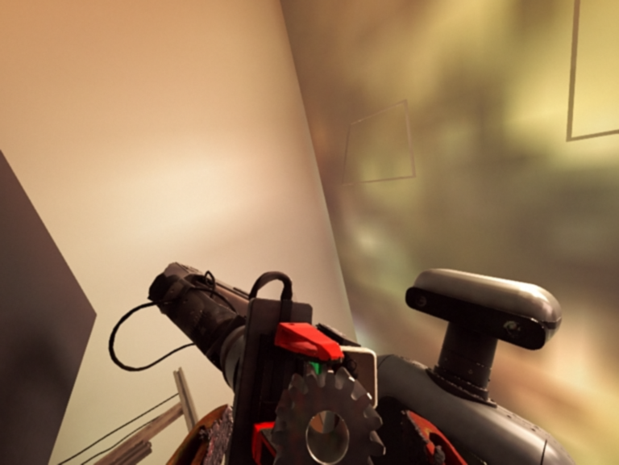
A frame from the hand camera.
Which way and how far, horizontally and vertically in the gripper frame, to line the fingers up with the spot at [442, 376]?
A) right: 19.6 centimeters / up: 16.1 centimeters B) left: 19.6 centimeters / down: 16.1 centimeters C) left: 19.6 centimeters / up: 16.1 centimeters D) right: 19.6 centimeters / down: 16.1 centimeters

D)

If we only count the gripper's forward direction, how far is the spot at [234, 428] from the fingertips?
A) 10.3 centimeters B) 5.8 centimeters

B)

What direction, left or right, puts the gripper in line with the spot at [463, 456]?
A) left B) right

B)

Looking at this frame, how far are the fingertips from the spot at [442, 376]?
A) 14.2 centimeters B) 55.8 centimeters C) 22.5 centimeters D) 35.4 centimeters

D)

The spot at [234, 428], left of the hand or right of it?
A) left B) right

A)

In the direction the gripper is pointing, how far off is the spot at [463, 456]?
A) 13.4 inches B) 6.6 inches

B)

